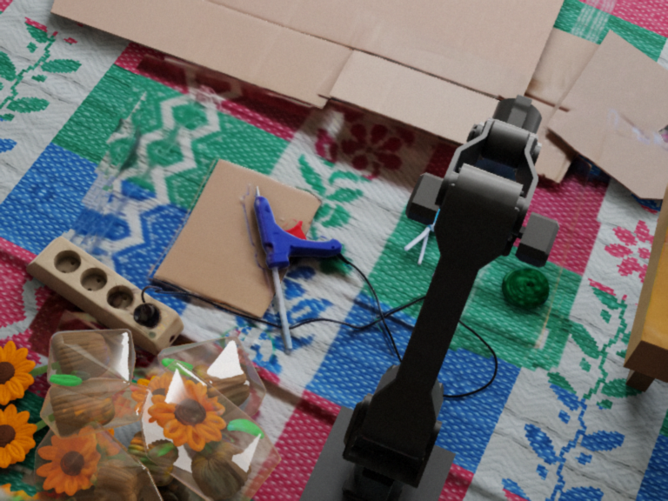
Please compute the straight-line distance between the dark green disc seen at (524, 289) and the bagged sunflower crafts seen at (176, 404). Roughly is fine.

around 53 centimeters

Please compute the straight-line distance between the blue hot glue gun seen at (287, 240) and the clear plastic package seen at (65, 419). Roughly is fine.

around 40 centimeters

Please compute the straight-line distance between the surface at (393, 76) and the beige power strip seen at (81, 278). Roughly is fine.

around 58 centimeters

Please compute the straight-line distance between the surface at (43, 165) and the surface at (79, 238). Roughly is fine.

around 14 centimeters

Please compute the straight-line distance between the surface at (256, 164) and the surface at (143, 250). Roughly is fine.

around 22 centimeters

Please compute the straight-line distance between the surface at (21, 178) and the surface at (508, 159). Roughly is fine.

around 82 centimeters

Depth reading at the surface at (393, 76)? Roughly is fine.

around 186 centimeters

